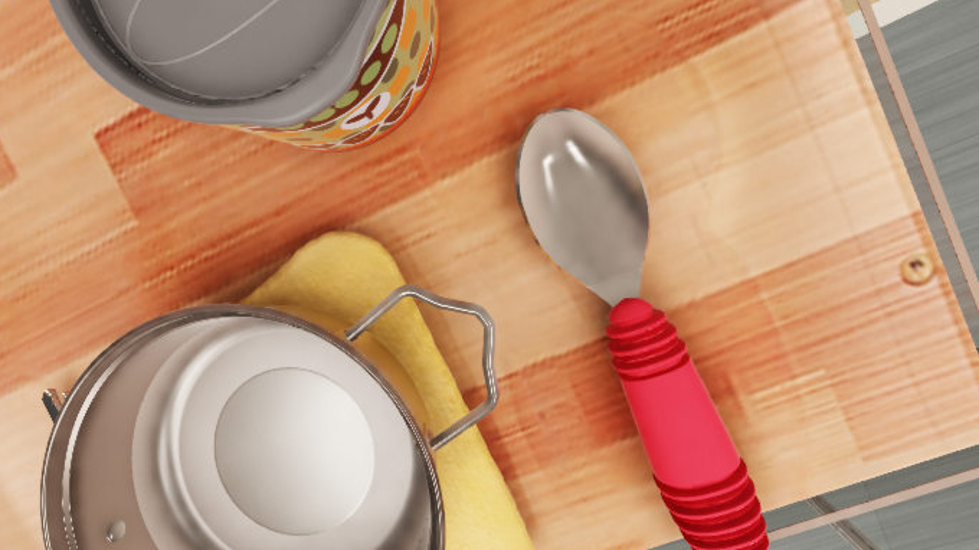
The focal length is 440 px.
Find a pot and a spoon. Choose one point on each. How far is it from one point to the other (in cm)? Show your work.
Pot: pixel (203, 513), depth ≈ 14.1 cm
Spoon: pixel (576, 231), depth ≈ 12.9 cm
Gap across the image ≈ 14.5 cm
Depth gap = 14.1 - 12.9 = 1.2 cm
Straight-line distance = √(gap across the image² + depth gap²) = √(14.5² + 1.2²) = 14.5 cm
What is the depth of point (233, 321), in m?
0.13
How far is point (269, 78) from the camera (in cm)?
8.4
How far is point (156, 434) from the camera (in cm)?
13.8
